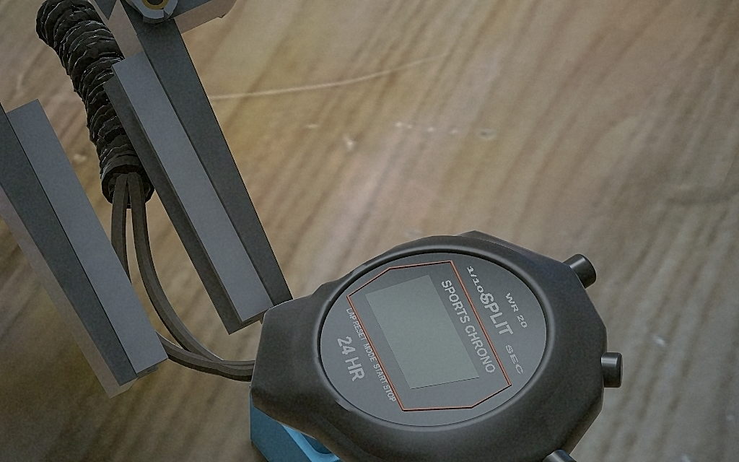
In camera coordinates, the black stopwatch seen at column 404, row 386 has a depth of 0.553 m.
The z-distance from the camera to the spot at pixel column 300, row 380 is 0.558 m.
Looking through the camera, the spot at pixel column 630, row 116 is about 0.772 m away.
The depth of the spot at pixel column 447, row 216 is 0.741 m.
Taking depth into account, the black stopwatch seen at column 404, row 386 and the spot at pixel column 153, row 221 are 0.198 m apart.
